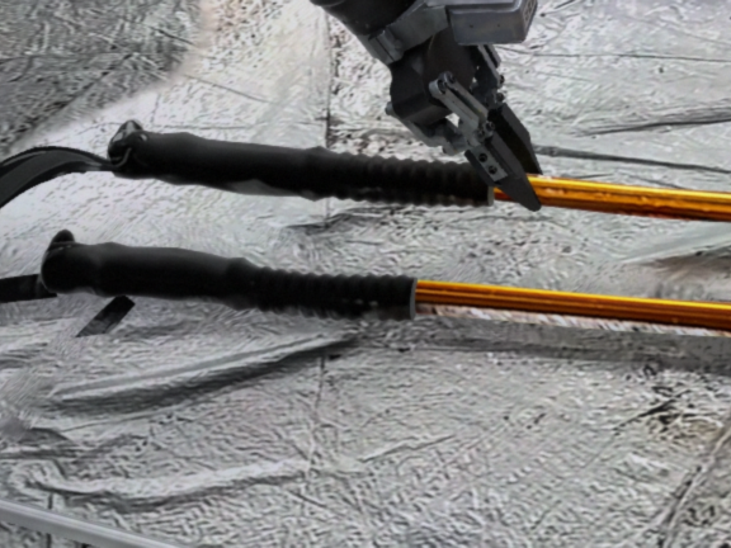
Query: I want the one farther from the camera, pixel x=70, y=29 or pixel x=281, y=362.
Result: pixel x=70, y=29
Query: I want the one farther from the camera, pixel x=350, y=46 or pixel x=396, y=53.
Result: pixel x=350, y=46
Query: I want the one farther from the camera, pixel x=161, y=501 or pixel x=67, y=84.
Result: pixel x=67, y=84
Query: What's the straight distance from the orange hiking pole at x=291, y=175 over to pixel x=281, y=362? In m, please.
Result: 0.12
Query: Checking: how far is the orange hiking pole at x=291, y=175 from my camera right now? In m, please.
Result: 1.92
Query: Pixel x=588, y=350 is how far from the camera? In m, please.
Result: 1.87
